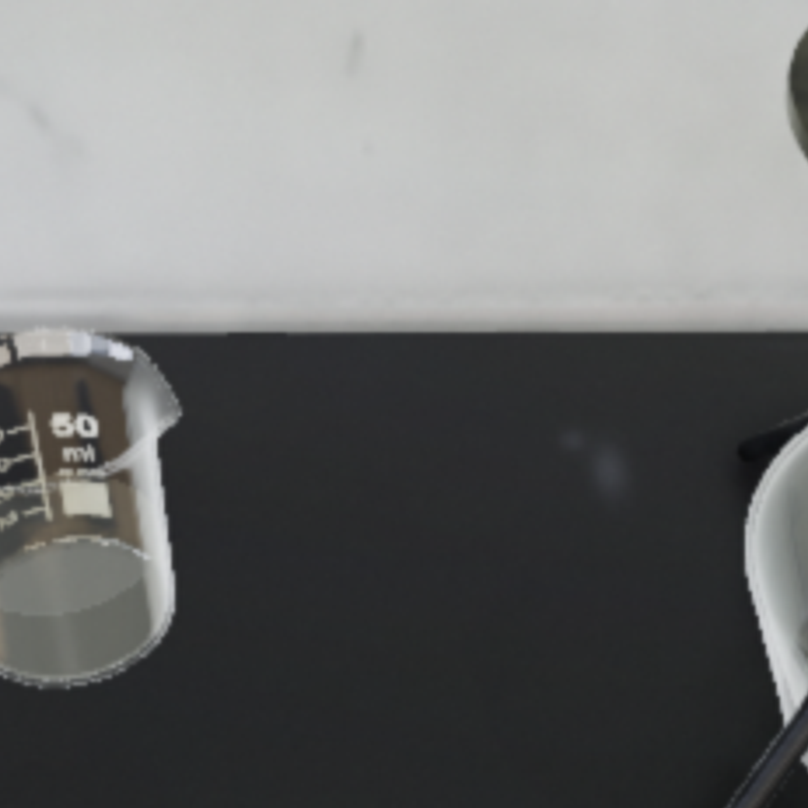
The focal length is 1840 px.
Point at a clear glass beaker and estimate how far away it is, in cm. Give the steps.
Location: (57, 431)
Endpoints: (10, 332), (121, 671)
Size in pixels = sqrt((121 - 10)^2 + (671 - 332)^2) = 357 px
Actual size: about 7.5 cm
Distance from the camera = focal length * actual size / size in pixels = 1840 * 7.5 / 357 = 38.7 cm
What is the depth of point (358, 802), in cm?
36.8
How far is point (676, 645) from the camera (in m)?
0.401
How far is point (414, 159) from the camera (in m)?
0.477
